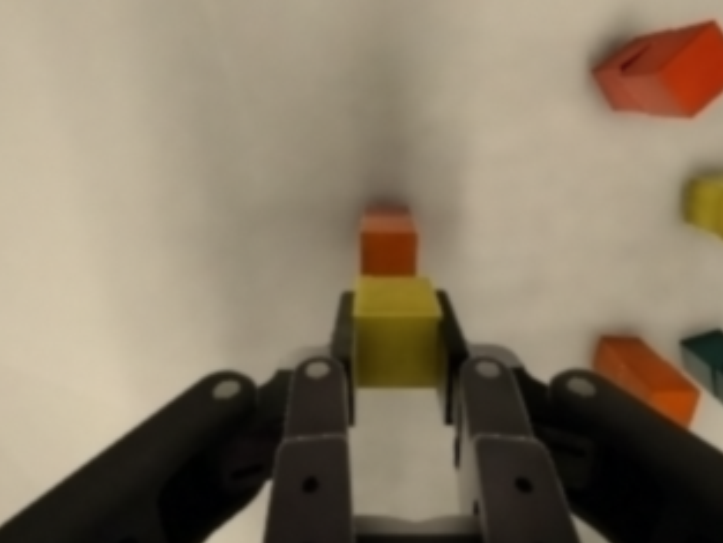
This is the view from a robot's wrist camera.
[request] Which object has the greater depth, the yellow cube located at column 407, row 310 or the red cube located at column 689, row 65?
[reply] The red cube.
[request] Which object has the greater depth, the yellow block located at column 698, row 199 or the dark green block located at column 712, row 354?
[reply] The dark green block.
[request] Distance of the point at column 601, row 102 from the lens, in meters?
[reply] 0.183 meters.
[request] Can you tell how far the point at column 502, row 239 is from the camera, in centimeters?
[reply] 21.9 centimeters.
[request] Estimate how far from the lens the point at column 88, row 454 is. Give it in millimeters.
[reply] 307 millimeters.
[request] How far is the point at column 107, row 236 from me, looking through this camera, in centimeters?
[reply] 23.0 centimeters.
